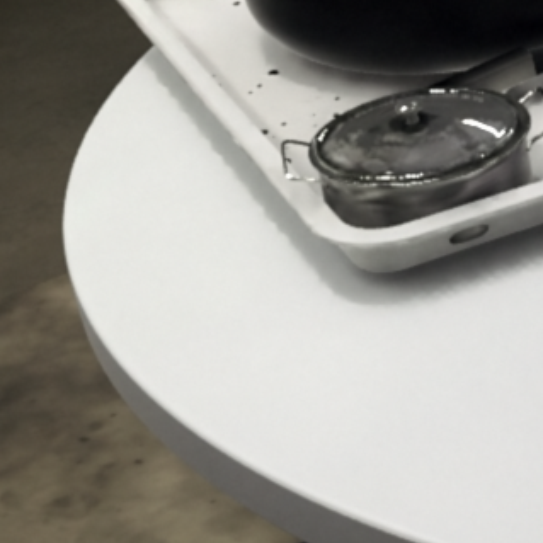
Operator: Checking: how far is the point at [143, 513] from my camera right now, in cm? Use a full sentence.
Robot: From the lens, the point at [143, 513] is about 197.2 centimetres away.
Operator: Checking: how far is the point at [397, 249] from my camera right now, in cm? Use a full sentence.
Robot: From the lens, the point at [397, 249] is about 82.1 centimetres away.
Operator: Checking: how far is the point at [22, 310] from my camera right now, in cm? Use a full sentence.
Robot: From the lens, the point at [22, 310] is about 240.3 centimetres away.
